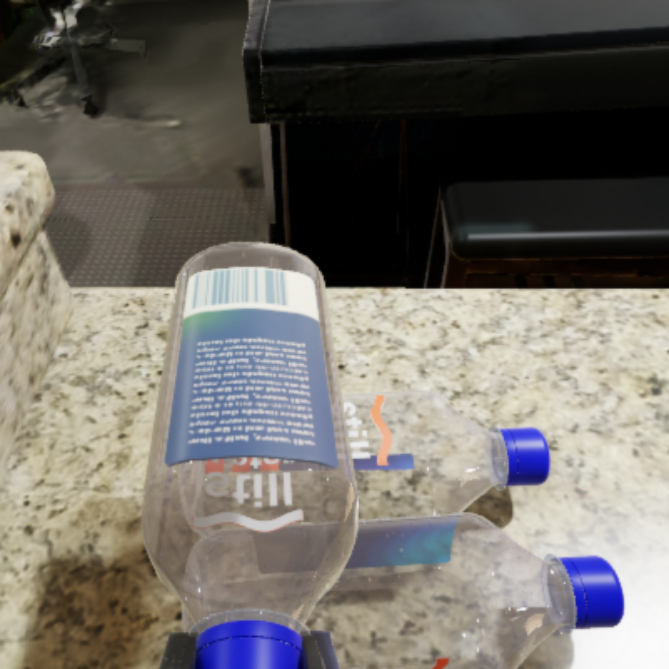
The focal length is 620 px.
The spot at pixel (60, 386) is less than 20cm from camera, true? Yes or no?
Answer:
no
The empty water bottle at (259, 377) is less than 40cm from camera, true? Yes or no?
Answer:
yes
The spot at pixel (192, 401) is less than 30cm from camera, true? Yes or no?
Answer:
yes
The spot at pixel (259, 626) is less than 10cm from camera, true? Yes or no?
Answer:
no
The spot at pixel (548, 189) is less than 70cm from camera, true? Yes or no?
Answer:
no
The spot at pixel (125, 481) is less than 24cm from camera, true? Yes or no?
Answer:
no
